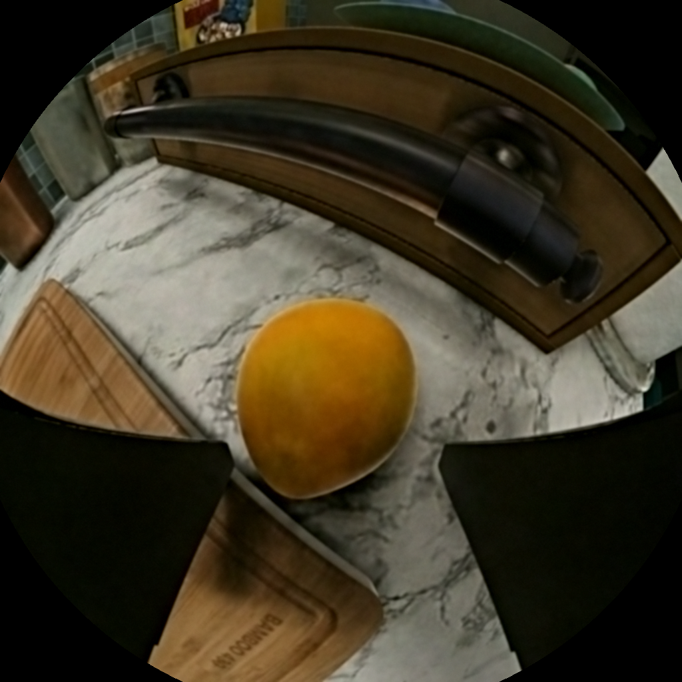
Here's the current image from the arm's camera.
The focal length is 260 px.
Prompt: Is the yellow fruit at 327,375 more than 2.7 cm from where the picture was taken?
Response: yes

Prompt: camera to the brown wooden bread box at 343,108 distance pls
Report lengths in centimetres.
Response: 5.2

Prompt: I wonder if the paper towel holder at 623,362 is further away from the camera than the grey canister at 110,160.
Response: no

Prompt: distance camera the surface at 545,447
Report lengths in centimetres.
Response: 3.3

Prompt: Where along the depth axis is the surface at 500,207, counting from the camera, in centimetres?
Response: 4.5

Prompt: Check which of the surface at 455,425 and the surface at 143,199 is farther from the camera.
Response: surface at 143,199

Prompt: How much further from the lens than the surface at 609,280 is the surface at 167,201, in centimetres?
Response: 8.9

